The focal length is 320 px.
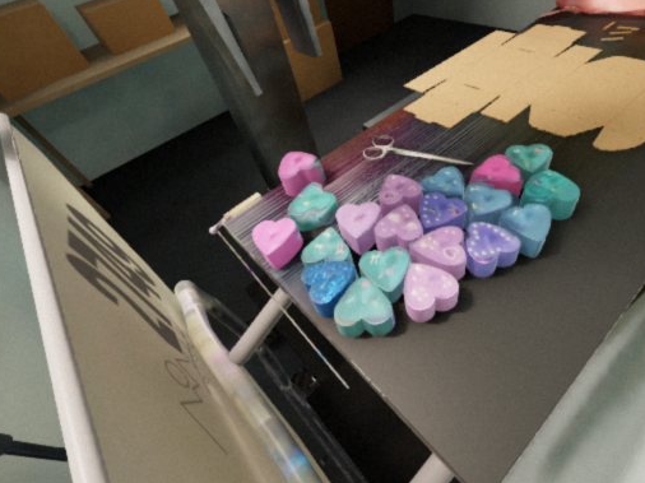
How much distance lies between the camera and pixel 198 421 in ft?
0.793

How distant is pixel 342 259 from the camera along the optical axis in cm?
26.0

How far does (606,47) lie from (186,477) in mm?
640

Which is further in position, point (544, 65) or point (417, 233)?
point (544, 65)

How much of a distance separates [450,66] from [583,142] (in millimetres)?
234

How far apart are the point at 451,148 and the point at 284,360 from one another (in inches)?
51.07

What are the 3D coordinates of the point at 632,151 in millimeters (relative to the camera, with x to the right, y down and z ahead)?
(301, -88, 274)

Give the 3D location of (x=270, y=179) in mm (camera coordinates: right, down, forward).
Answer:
(-110, -147, 824)

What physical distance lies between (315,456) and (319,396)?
74.1 centimetres

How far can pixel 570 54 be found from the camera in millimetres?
408

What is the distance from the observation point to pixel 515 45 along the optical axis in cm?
45.9

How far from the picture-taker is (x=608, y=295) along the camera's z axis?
0.197 m

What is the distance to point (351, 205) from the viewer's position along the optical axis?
0.955 feet

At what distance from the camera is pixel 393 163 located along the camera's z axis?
35.4 centimetres

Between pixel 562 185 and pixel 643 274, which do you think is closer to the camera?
pixel 643 274

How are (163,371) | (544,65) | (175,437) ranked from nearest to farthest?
(175,437) < (163,371) < (544,65)

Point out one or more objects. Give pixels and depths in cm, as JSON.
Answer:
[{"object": "teal heart candle", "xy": [320, 212], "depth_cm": 30.6}, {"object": "violet heart candle", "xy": [502, 244], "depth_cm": 22.7}, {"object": "glittering blue heart candle", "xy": [319, 288], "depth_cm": 24.4}, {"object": "unfolded brown cardboard box", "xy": [616, 101], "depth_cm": 32.3}]

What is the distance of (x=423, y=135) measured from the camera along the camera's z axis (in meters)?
0.373
